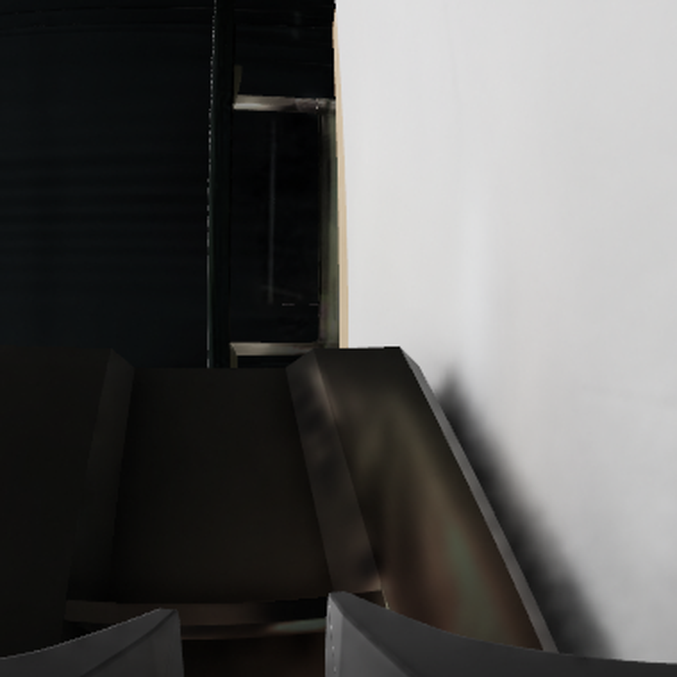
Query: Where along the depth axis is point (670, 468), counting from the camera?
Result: about 9.1 centimetres
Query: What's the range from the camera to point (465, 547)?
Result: about 11.9 centimetres
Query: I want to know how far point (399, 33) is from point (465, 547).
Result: about 20.9 centimetres
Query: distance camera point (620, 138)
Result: about 10.0 centimetres
